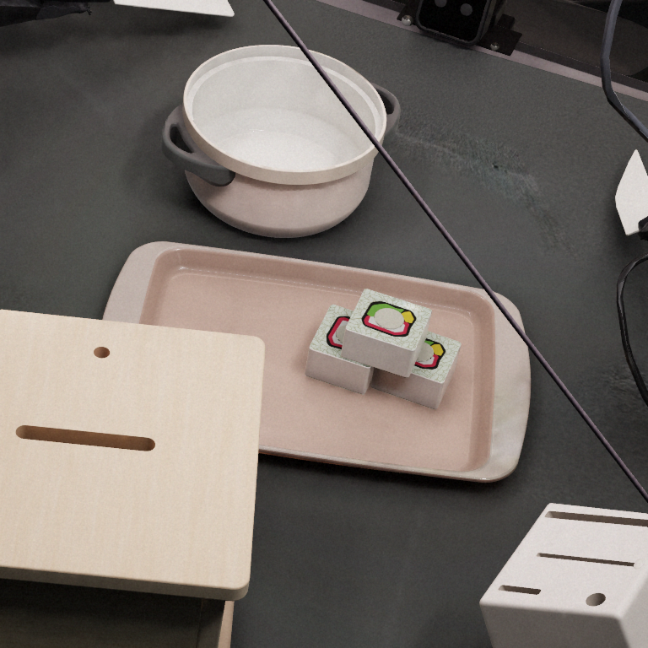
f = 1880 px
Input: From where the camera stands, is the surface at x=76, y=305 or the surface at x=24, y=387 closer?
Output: surface at x=24, y=387
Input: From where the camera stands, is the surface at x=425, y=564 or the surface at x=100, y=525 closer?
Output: surface at x=100, y=525
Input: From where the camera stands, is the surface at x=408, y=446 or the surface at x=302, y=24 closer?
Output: surface at x=408, y=446
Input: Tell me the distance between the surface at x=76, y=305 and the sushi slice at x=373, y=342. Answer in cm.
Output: 17.1
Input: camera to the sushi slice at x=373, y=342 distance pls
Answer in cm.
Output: 98.3
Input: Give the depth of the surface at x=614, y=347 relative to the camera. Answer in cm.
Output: 106.5
